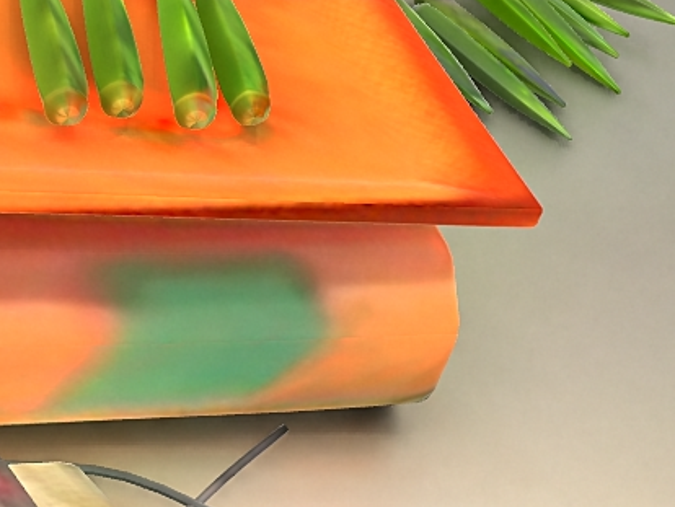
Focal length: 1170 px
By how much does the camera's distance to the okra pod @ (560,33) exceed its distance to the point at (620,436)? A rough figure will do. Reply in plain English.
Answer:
The okra pod @ (560,33) is farther from the camera than the point at (620,436) by 0.26 metres.
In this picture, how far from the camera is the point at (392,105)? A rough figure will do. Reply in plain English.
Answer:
From the look of it, the point at (392,105) is 0.53 metres from the camera.
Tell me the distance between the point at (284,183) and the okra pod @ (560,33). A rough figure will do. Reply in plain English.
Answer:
Taking depth into account, the point at (284,183) and the okra pod @ (560,33) are 0.42 metres apart.
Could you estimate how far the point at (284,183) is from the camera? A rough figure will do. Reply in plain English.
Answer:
The estimated depth of the point at (284,183) from the camera is 0.47 metres.
